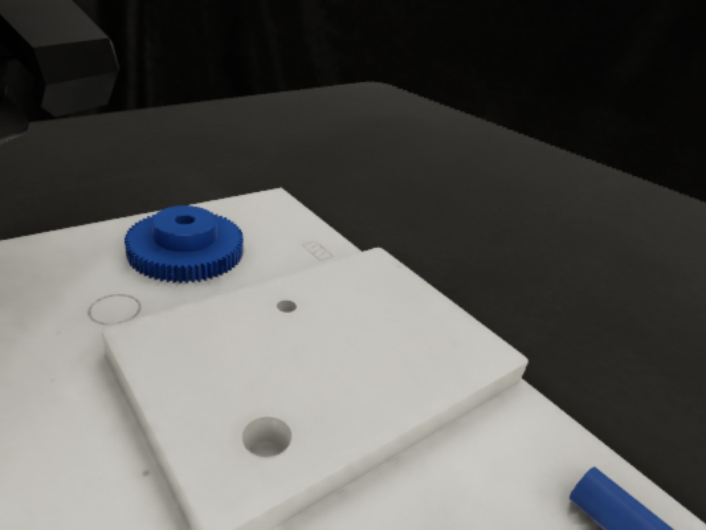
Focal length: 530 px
- How far does the blue rod seen at x=596, y=488 lie from the point of view of this shot (inches)?
- 7.1in
- For this image, is the camera closer to point x=335, y=198 or not, when compared with point x=265, y=304?
- No
- Between the large blue gear seen at x=152, y=247 and point x=343, y=109, what's closest to the camera?
- The large blue gear seen at x=152, y=247
